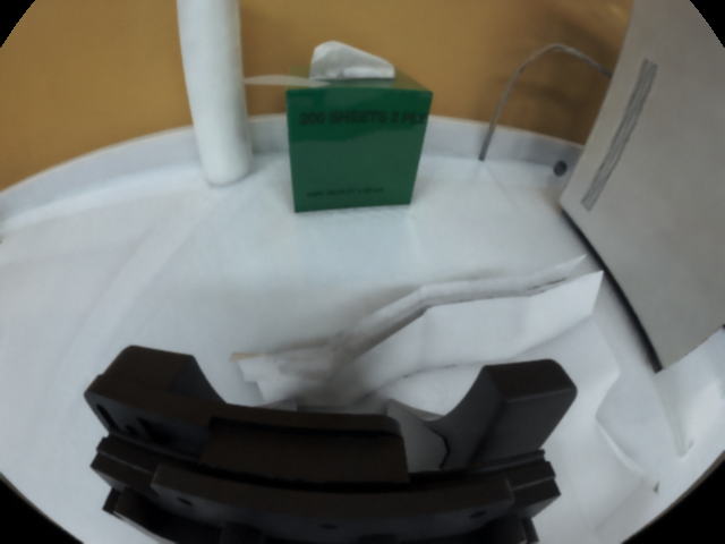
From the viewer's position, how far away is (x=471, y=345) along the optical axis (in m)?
0.16

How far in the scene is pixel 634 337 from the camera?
0.643ft

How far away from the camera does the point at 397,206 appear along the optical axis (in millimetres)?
284

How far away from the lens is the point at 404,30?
0.842 feet

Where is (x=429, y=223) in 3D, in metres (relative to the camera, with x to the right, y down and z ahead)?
(0.064, -0.046, 0.271)

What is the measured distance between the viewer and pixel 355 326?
0.445ft

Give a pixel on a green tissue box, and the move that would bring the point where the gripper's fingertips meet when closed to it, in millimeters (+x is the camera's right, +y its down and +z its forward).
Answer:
[372,162], offset (19, -168, 89)

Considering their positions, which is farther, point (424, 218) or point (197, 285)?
point (424, 218)

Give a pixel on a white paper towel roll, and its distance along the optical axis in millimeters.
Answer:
(209, 95), 215 millimeters

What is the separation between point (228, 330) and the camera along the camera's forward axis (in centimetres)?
18.5

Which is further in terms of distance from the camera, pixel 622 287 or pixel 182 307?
pixel 622 287

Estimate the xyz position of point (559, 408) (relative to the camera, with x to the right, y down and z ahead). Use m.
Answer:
(0.040, 0.028, 0.046)

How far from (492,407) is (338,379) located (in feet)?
0.30

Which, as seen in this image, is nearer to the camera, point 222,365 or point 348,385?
point 348,385

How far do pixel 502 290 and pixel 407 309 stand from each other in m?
0.05

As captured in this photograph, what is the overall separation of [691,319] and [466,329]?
219mm

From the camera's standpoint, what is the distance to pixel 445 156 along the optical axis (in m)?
0.37

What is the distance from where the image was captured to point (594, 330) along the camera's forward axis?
15.4 centimetres

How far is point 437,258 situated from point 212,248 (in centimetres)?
19.4
